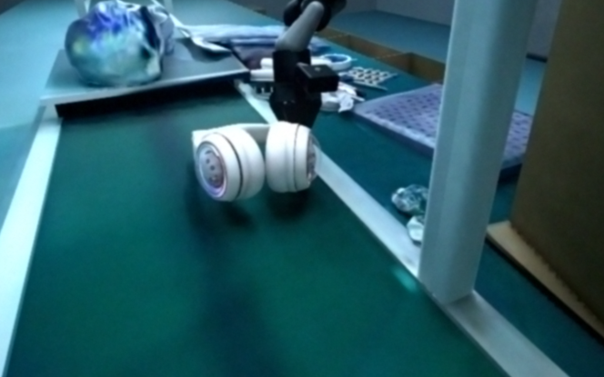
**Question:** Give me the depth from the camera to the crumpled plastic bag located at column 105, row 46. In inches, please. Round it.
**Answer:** 28

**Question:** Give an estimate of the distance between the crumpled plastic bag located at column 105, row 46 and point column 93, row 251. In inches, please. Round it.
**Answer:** 18

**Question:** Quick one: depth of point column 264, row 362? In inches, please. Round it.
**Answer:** 14

